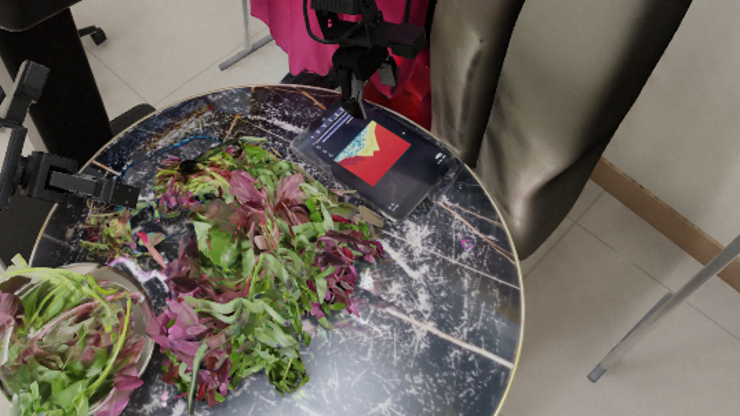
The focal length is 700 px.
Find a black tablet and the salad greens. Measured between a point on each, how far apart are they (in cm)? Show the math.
Black tablet: pixel (392, 188), depth ≈ 118.7 cm
Salad greens: pixel (73, 390), depth ≈ 94.7 cm
Gap across the image ≈ 53.9 cm
Depth gap = 118.7 - 94.7 = 24.0 cm
Straight-line distance = √(gap across the image² + depth gap²) = √(53.9² + 24.0²) = 59.0 cm
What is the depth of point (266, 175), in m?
1.149
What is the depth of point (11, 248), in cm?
173.7
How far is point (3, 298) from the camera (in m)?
1.009
